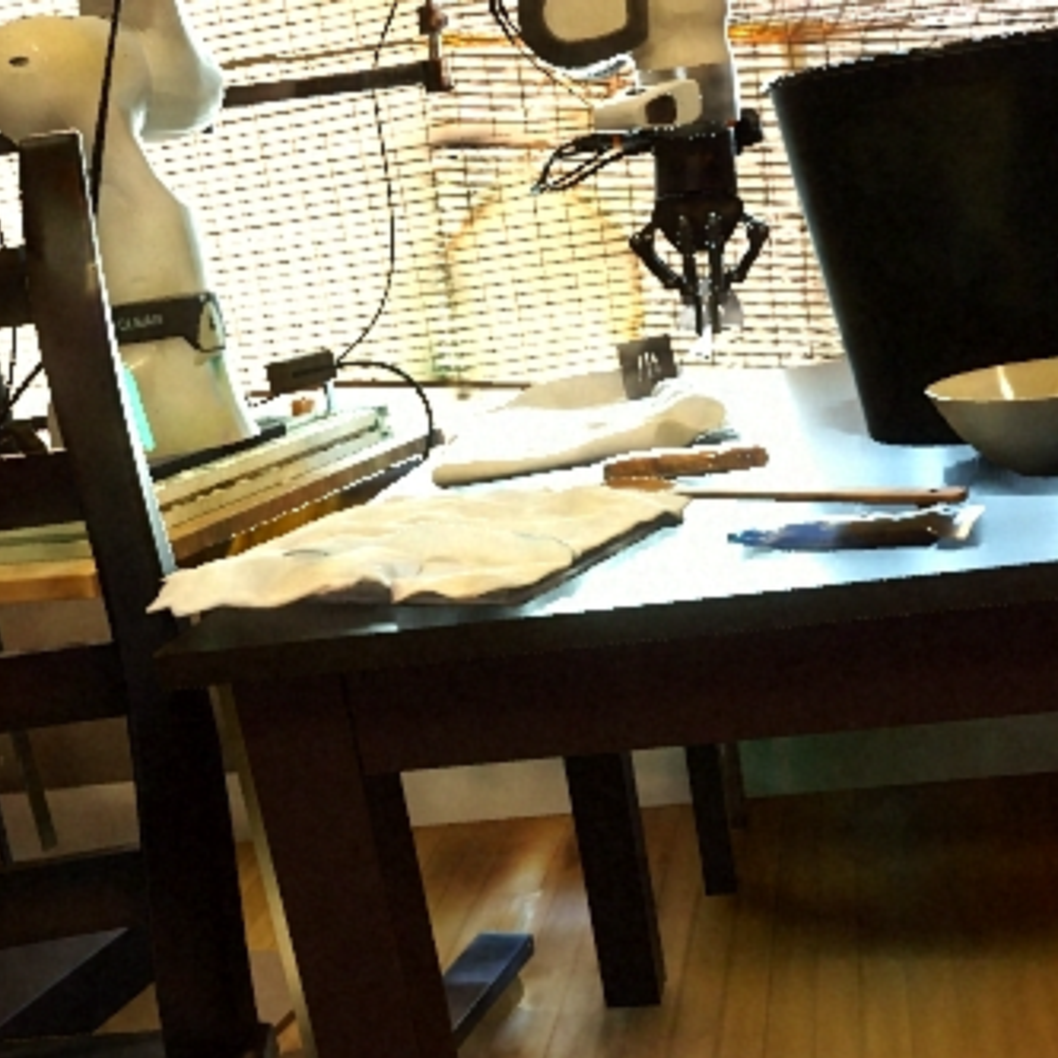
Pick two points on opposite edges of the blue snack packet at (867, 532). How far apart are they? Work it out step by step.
Actual size ≈ 13.2 cm
Edge pixels: (740, 543), (975, 523)
Size in the image = √((975 - 740)² + (543 - 523)²) = 236 px
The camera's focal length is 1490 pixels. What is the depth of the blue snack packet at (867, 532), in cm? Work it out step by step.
Depth = focal length × actual size / size in the image = 1490 × 13.2 / 236 = 83.3 cm
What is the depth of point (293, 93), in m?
1.806
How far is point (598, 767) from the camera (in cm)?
176.8
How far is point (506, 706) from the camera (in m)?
0.894
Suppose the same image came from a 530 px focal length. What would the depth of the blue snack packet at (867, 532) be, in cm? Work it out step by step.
Depth = focal length × actual size / size in the image = 530 × 13.2 / 236 = 29.6 cm
